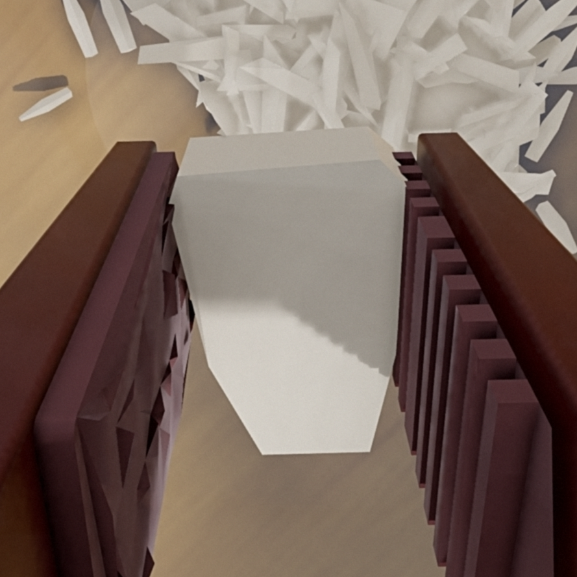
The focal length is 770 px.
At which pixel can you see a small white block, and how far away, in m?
[267, 208], 0.066 m

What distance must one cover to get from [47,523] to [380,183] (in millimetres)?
39

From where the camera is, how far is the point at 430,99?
0.150m

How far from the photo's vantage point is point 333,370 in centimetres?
7.4

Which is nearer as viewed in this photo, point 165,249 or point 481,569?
point 481,569

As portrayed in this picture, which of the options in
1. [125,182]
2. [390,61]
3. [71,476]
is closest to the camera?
[71,476]

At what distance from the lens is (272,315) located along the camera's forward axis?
0.071m

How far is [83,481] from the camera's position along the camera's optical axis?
38 mm

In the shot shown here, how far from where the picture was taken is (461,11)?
5.72 inches

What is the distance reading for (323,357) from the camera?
73mm

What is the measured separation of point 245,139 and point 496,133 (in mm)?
93

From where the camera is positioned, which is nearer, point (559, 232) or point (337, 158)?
point (337, 158)

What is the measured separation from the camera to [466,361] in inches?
1.82

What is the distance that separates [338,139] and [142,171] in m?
0.018

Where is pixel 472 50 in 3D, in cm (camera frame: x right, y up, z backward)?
(3.5, 4.6, -15.0)

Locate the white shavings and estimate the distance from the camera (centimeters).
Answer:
(342, 46), 14.0 centimeters

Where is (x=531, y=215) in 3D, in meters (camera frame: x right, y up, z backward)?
(0.018, 0.005, -0.056)

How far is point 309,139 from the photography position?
7.1cm

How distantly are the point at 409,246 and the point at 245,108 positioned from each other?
9.1cm
